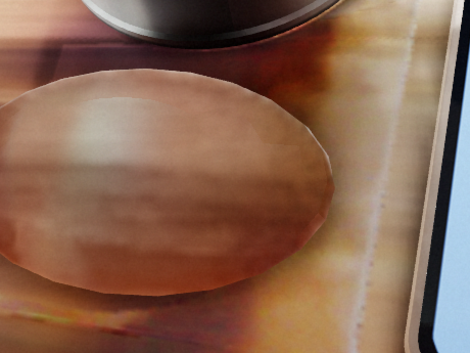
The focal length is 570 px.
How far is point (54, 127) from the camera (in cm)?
17.0
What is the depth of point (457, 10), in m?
0.180
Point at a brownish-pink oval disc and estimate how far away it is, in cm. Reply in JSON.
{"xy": [158, 192], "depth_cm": 15.1}
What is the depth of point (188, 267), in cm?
14.8
